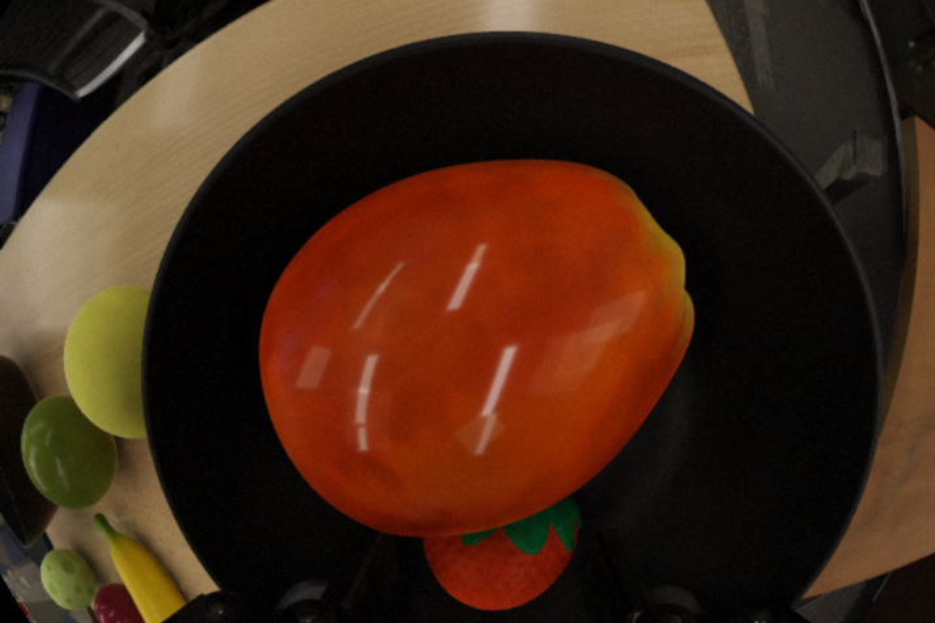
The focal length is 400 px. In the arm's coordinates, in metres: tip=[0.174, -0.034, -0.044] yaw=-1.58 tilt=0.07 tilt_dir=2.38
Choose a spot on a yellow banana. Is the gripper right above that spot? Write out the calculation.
Yellow banana: pixel (157, 576)
Where the gripper would land: (497, 507)
Error right in the picture ≈ -0.217 m
Error up in the picture ≈ -0.104 m
Picture right, in the arm's axes = (cos(yaw), sin(yaw)) = (cos(-1.58), sin(-1.58)) = (-0.009, -1.000)
Picture up, in the arm's axes = (-sin(yaw), cos(yaw)) = (1.000, -0.009)
Move = error right · picture right + error up · picture up = -0.217 · (-0.009, -1.000) + (-0.104) · (1.000, -0.009) = (-0.102, 0.218) m
Target = tip + move = (0.174, -0.034) + (-0.102, 0.218) = (0.072, 0.184) m
Distance to move = √((-0.102)² + 0.218²) = 0.241 m
Lined up (within 0.02 m)? 0.241 ≥ 0.02, so no
